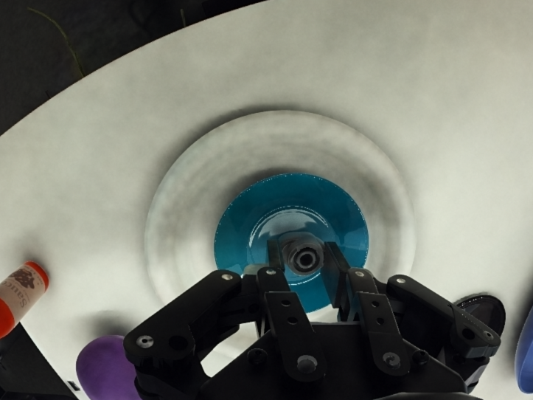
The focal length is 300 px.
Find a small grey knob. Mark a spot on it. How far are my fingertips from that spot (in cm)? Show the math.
Where the fingertips would meet: pixel (301, 253), depth ≈ 17.2 cm
Small grey knob: pixel (293, 245), depth ≈ 16.0 cm
Forward = object depth - fingertip depth = 16.0 - 17.2 = -1.2 cm
Right of the fingertips ≈ -0.7 cm
Down from the fingertips ≈ -0.5 cm
Total distance = sqrt(forward^2 + right^2 + down^2) = sqrt((-1.2)^2 + (-0.7)^2 + (-0.5)^2) = 1.5 cm
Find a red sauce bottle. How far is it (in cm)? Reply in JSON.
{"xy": [20, 298], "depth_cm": 17.7}
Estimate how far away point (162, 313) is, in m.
0.10
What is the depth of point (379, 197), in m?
0.17
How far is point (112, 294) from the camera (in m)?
0.22
